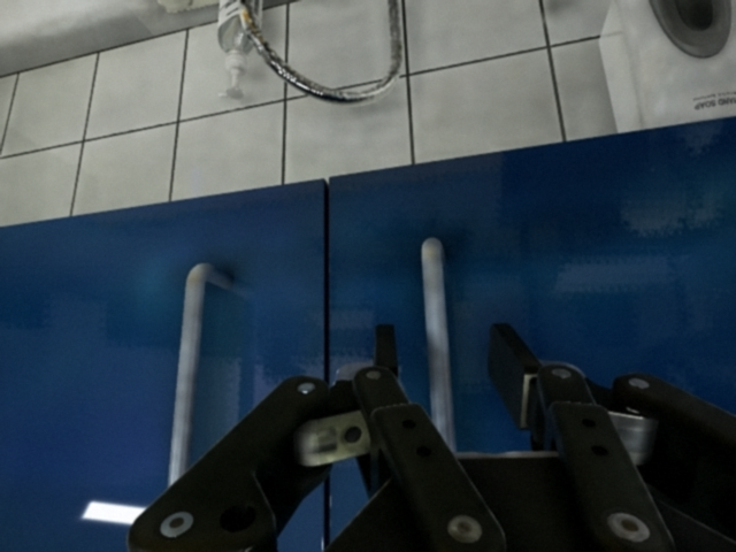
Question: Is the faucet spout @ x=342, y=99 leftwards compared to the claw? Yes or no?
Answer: Yes.

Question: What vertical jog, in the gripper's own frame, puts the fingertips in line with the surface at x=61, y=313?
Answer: Down: 1.8 centimeters.

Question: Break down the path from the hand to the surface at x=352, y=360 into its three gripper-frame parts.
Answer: Left: 3.5 centimeters; down: 2.0 centimeters; forward: 2.5 centimeters.

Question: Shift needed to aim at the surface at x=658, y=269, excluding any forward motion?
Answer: Right: 8.9 centimeters; up: 2.6 centimeters.

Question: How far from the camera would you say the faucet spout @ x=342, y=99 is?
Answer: 53.0 centimeters.

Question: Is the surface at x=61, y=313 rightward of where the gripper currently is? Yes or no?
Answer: No.

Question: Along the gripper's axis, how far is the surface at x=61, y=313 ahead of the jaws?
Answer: 7.8 centimeters.

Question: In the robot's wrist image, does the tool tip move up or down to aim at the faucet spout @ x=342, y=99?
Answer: Up.

